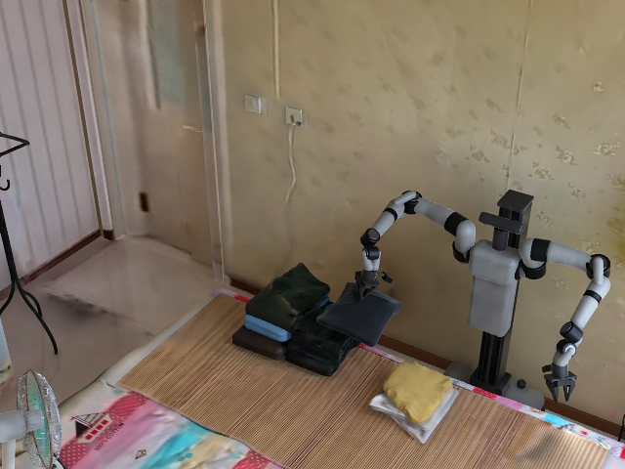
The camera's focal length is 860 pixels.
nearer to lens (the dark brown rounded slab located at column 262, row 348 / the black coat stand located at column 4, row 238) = the dark brown rounded slab
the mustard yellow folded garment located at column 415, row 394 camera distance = 3.35 m
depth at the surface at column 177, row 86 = 4.65 m
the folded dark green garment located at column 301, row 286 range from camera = 3.75 m
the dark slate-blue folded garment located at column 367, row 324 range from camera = 3.40 m
